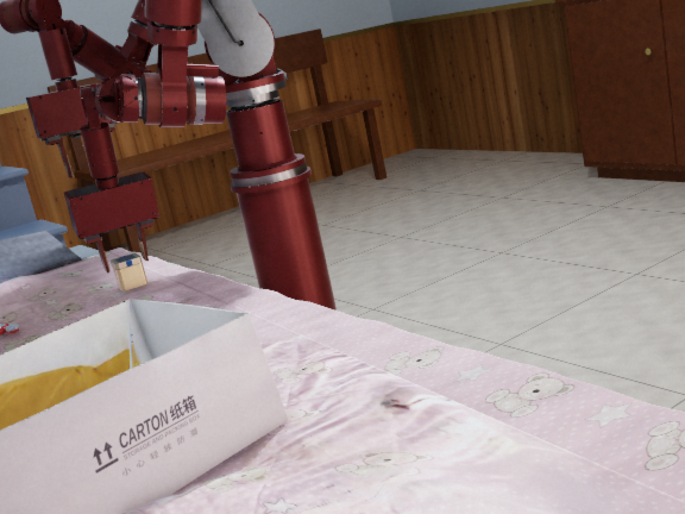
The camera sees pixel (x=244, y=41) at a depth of 146 cm.
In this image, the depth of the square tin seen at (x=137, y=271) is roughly 160 cm.
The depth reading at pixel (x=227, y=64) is 146 cm.
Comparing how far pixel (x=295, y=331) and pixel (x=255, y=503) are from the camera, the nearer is pixel (x=255, y=503).
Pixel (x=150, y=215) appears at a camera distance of 158 cm.
